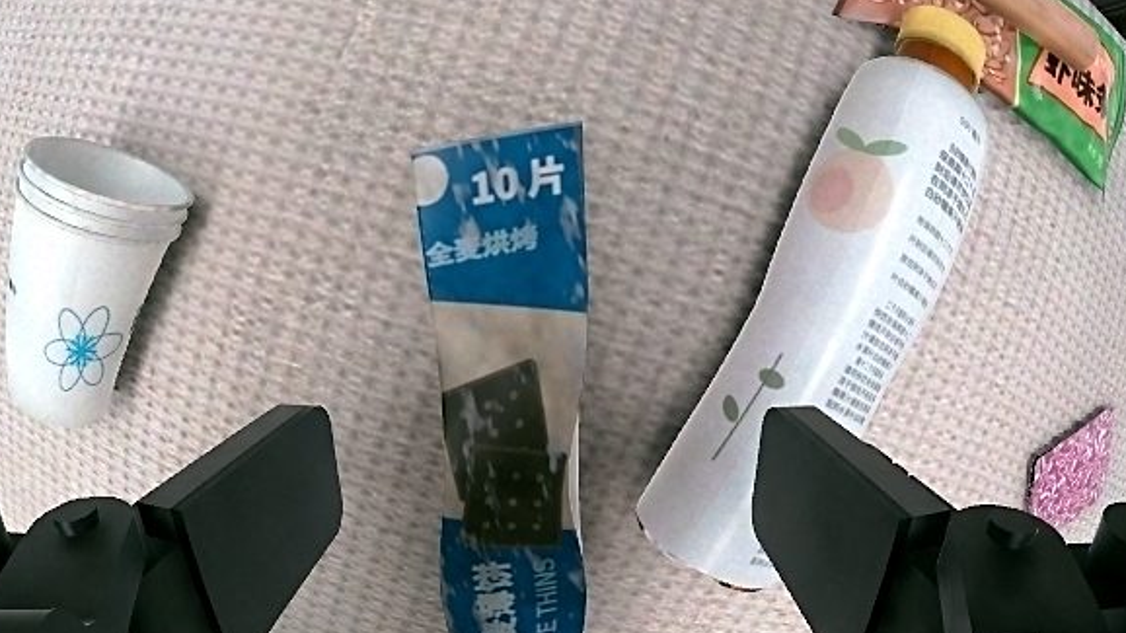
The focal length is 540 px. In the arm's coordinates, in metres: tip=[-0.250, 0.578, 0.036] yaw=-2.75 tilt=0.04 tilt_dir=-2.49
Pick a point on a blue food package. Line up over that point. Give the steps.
Blue food package: pixel (493, 445)
Spot straight below the gripper: (542, 361)
Gap right in the image ≈ -0.014 m
Gap up in the image ≈ -0.024 m
Image right, in the arm's axes = (cos(yaw), sin(yaw)) = (cos(-2.75), sin(-2.75)) = (-0.924, -0.382)
Image up, in the arm's axes = (-sin(yaw), cos(yaw)) = (0.382, -0.924)
Move = gap right · image right + gap up · image up = -0.014 · (-0.924, -0.382) + (-0.024) · (0.382, -0.924) = (0.004, 0.028) m
Goal = tip + move = (-0.250, 0.578) + (0.004, 0.028) = (-0.246, 0.606) m
Length of the move = √(0.004² + 0.028²) = 0.028 m
Lined up before moving (within 0.02 m)? 0.028 ≥ 0.02, so no
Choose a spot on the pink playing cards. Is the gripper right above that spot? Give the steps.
Pink playing cards: pixel (1089, 464)
Spot straight below the gripper: (542, 361)
Gap right in the image ≈ 0.330 m
Gap up in the image ≈ -0.082 m
Image right, in the arm's axes = (cos(yaw), sin(yaw)) = (cos(-2.75), sin(-2.75)) = (-0.924, -0.382)
Image up, in the arm's axes = (-sin(yaw), cos(yaw)) = (0.382, -0.924)
Move = gap right · image right + gap up · image up = 0.330 · (-0.924, -0.382) + (-0.082) · (0.382, -0.924) = (-0.336, -0.050) m
Goal = tip + move = (-0.250, 0.578) + (-0.336, -0.050) = (-0.586, 0.528) m
Length of the move = √((-0.336)² + (-0.050)²) = 0.340 m
Lined up (within 0.02 m)? 0.340 ≥ 0.02, so no
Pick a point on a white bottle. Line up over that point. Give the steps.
White bottle: pixel (887, 223)
Spot straight below the gripper: (542, 361)
Gap right in the image ≈ 0.099 m
Gap up in the image ≈ 0.041 m
Image right, in the arm's axes = (cos(yaw), sin(yaw)) = (cos(-2.75), sin(-2.75)) = (-0.924, -0.382)
Image up, in the arm's axes = (-sin(yaw), cos(yaw)) = (0.382, -0.924)
Move = gap right · image right + gap up · image up = 0.099 · (-0.924, -0.382) + 0.041 · (0.382, -0.924) = (-0.076, -0.076) m
Goal = tip + move = (-0.250, 0.578) + (-0.076, -0.076) = (-0.326, 0.502) m
Length of the move = √((-0.076)² + (-0.076)²) = 0.107 m
Lined up before moving (within 0.02 m)? 0.107 ≥ 0.02, so no
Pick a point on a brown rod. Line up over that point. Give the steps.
Brown rod: pixel (1023, 0)
Spot straight below the gripper: (542, 361)
Gap right in the image ≈ 0.198 m
Gap up in the image ≈ 0.147 m
Image right, in the arm's axes = (cos(yaw), sin(yaw)) = (cos(-2.75), sin(-2.75)) = (-0.924, -0.382)
Image up, in the arm's axes = (-sin(yaw), cos(yaw)) = (0.382, -0.924)
Move = gap right · image right + gap up · image up = 0.198 · (-0.924, -0.382) + 0.147 · (0.382, -0.924) = (-0.127, -0.211) m
Goal = tip + move = (-0.250, 0.578) + (-0.127, -0.211) = (-0.377, 0.367) m
Length of the move = √((-0.127)² + (-0.211)²) = 0.246 m
Lined up before moving (within 0.02 m)? 0.246 ≥ 0.02, so no
